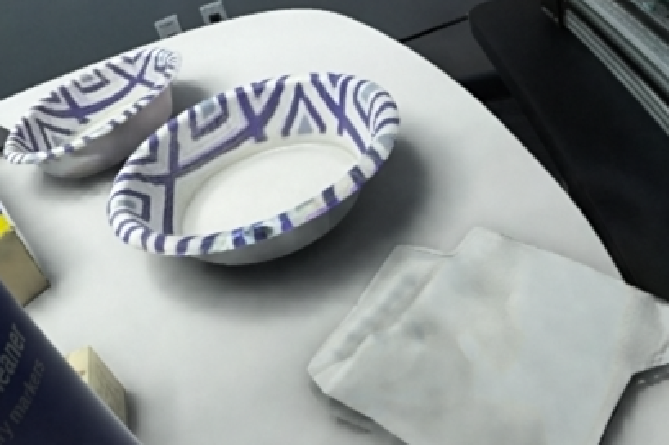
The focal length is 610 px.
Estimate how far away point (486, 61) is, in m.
1.688
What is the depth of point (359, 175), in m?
0.244
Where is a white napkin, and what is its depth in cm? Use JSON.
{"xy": [530, 350], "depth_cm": 19.6}
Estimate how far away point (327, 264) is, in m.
0.270
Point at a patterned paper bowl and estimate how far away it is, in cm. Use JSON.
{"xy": [269, 144], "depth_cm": 34.9}
